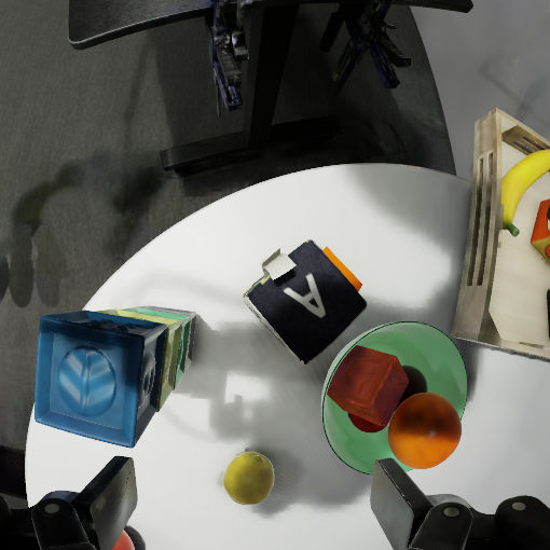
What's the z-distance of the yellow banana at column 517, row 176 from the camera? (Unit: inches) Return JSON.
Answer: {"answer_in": 14.6}
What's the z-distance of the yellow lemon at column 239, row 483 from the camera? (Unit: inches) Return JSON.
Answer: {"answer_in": 11.7}
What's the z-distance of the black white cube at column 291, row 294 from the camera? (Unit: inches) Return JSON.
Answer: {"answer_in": 11.1}
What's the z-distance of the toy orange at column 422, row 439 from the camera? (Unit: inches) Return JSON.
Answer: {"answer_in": 9.9}
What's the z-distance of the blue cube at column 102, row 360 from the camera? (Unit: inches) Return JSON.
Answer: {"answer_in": 5.5}
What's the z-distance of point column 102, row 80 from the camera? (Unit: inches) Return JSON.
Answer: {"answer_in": 42.9}
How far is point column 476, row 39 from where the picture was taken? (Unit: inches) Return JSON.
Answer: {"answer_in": 35.8}
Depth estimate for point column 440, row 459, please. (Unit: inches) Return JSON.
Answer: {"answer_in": 9.9}
